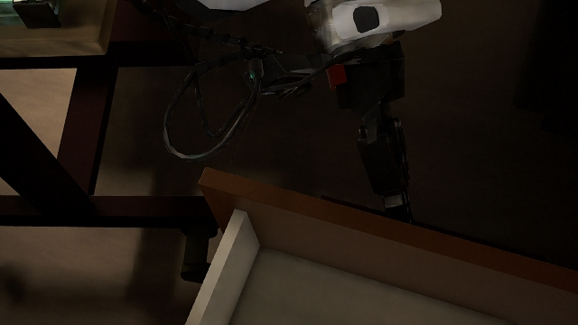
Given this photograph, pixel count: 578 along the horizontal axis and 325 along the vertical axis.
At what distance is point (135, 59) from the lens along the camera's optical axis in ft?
4.943

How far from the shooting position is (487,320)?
2.312 ft

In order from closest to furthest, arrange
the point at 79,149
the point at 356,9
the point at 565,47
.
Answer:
the point at 356,9 → the point at 565,47 → the point at 79,149

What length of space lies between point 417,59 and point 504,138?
10.96 inches

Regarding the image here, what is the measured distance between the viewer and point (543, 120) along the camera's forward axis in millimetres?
1533

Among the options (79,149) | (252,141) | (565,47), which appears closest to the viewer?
(565,47)

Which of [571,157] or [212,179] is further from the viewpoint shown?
[571,157]

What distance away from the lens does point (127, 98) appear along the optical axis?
5.751 ft

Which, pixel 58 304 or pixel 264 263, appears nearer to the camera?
pixel 264 263

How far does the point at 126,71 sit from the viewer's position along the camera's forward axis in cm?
179.2

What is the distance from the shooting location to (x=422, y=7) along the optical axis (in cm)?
63.5

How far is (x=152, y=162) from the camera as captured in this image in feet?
5.448

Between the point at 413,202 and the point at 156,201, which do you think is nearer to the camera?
the point at 156,201

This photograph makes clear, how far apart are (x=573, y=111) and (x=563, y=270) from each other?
0.956 meters

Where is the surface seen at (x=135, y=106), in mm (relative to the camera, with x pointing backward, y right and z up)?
(-1740, -359, 133)

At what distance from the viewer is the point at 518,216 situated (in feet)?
4.924

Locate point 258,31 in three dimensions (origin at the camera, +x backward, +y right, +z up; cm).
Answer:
(-180.5, -7.4, 32.0)

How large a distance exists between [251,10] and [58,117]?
21.06 inches

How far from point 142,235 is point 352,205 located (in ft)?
3.077

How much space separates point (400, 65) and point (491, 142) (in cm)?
94.9

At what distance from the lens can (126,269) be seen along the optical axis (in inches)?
60.79

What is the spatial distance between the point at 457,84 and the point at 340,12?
3.473ft

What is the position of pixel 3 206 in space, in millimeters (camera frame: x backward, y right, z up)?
(-1424, -549, -84)
